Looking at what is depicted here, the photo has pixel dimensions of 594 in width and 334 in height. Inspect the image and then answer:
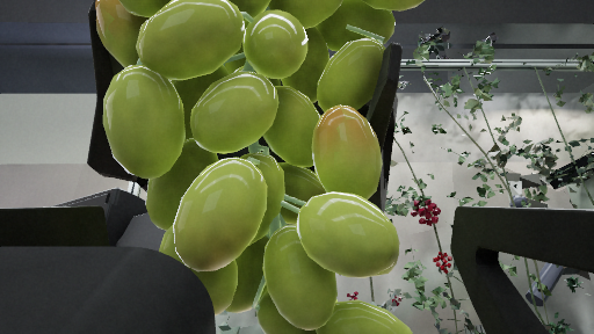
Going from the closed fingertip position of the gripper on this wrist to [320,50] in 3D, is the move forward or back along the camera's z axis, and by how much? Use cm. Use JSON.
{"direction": "forward", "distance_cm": 1.8}

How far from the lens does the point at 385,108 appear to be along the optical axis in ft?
0.363

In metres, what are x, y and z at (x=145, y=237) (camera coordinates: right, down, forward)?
(-0.135, 0.062, 0.334)

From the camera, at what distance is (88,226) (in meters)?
0.099

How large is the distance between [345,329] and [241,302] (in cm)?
3.4

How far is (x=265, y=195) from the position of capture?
0.292 ft

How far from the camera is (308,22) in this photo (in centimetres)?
11.6

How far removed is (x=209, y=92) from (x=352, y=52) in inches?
1.88

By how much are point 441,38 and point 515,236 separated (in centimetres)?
192.4

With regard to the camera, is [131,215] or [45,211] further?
[131,215]

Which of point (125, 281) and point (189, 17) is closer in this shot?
point (125, 281)

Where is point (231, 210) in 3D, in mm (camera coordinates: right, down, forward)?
(-14, 9, 80)

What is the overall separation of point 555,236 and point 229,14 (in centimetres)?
8.3

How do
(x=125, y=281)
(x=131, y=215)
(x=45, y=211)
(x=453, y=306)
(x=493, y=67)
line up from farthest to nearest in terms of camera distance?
1. (x=493, y=67)
2. (x=453, y=306)
3. (x=131, y=215)
4. (x=45, y=211)
5. (x=125, y=281)

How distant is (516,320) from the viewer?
0.269ft

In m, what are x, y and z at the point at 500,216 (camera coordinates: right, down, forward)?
(0.045, 0.011, 0.083)

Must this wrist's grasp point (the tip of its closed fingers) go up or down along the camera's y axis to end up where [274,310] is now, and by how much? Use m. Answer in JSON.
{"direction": "down", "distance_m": 0.023}

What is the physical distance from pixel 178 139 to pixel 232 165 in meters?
0.017

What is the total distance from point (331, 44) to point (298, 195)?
55 mm

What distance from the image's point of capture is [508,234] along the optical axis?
0.264ft

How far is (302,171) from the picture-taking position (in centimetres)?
11.9

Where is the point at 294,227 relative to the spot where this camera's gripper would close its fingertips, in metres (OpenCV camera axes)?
(0.004, -0.001, -0.005)

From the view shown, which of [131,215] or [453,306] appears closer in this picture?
[131,215]

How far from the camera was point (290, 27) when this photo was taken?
3.96 inches

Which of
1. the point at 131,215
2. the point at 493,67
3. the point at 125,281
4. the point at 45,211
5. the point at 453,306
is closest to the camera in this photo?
the point at 125,281

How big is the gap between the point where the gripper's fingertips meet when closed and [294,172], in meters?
0.019

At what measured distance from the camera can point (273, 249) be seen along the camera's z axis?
0.326ft
